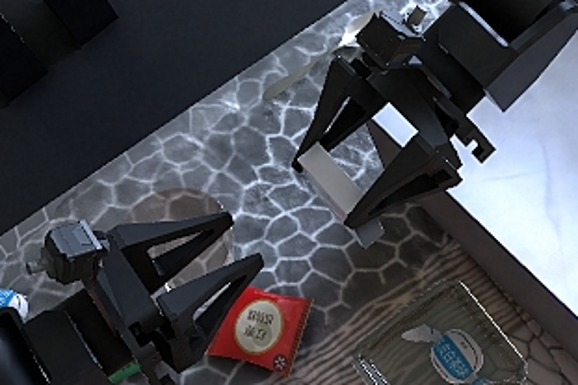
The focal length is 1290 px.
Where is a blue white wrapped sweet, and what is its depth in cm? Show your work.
Position in the image: (454, 356)
Edge pixels: (436, 368), (470, 335)
Apparent size = sqrt((470 - 436)**2 + (368 - 335)**2) = 47 px
Physical size ~ 3.5 cm
Distance from the camera = focal length * physical size / apparent size = 1290 * 3.5 / 47 = 96.1 cm
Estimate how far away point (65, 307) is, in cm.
80.6
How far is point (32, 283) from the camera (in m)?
1.065
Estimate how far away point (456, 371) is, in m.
0.947
